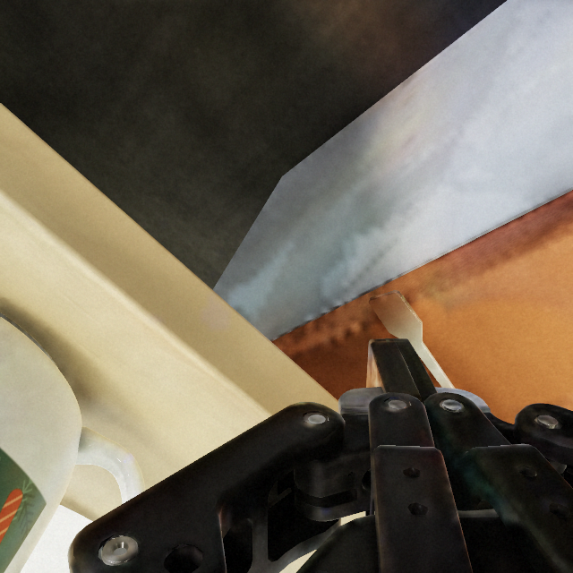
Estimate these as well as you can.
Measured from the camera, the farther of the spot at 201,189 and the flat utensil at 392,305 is the spot at 201,189.
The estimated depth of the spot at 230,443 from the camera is 10.9 centimetres.
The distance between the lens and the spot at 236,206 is 107.8 centimetres.
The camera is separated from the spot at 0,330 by 19.0 centimetres.
